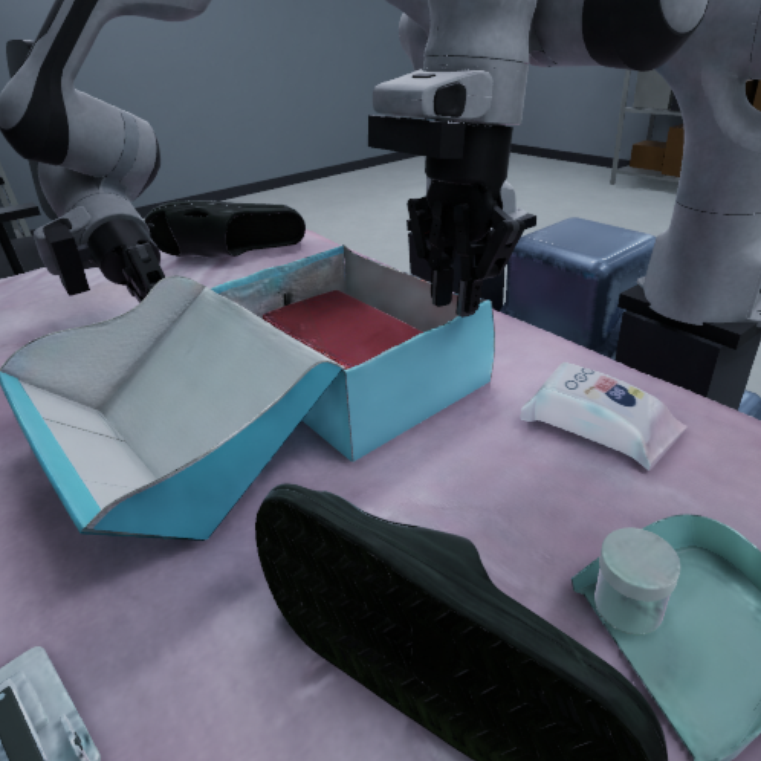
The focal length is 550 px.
<question>How about the white pack, does it exceed 0.2 m across?</question>
<answer>no</answer>
<question>Farther one, the white pack or the small round jar near x=622, y=616? Tell me briefly.</question>
<answer>The white pack is deeper.</answer>
<question>closer one? the open shoebox near x=210, y=364 / the green dustpan near x=757, y=633
Tell me briefly.</question>
<answer>The green dustpan, by the look of it.</answer>
<question>Please, the length of the white pack in m? Tell me briefly.</question>
<answer>Somewhere around 0.136 m.</answer>
